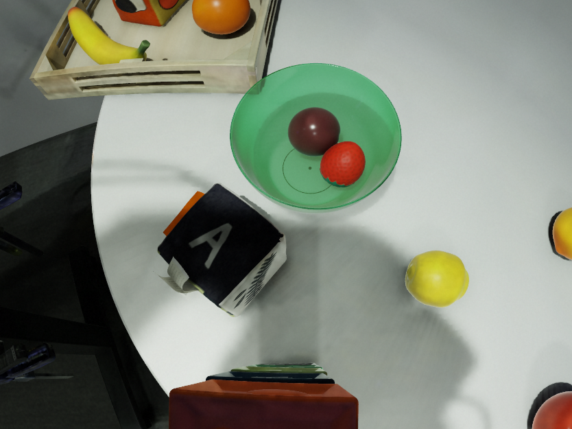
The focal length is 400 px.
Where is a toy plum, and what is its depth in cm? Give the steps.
Position in the image: (304, 133)
Edge pixels: (293, 148), (333, 114)
Apparent span = sqrt((333 - 293)^2 + (148 - 114)^2) = 52 px
Actual span ≈ 5.2 cm
Depth = focal length * actual span / apparent span = 400 * 5.2 / 52 = 40.0 cm
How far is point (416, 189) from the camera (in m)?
0.41
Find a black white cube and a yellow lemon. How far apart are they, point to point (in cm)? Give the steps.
Black white cube: pixel (209, 250), depth ≈ 31.0 cm
Yellow lemon: pixel (431, 283), depth ≈ 33.5 cm
Offset across the image ≈ 19.0 cm
Depth offset = 33.5 - 31.0 = 2.5 cm
Total distance = sqrt(offset across the image^2 + depth offset^2) = sqrt(19.0^2 + 2.5^2) = 19.2 cm
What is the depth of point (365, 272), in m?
0.39
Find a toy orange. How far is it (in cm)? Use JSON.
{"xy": [226, 17], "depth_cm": 40.4}
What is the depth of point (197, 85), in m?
0.42
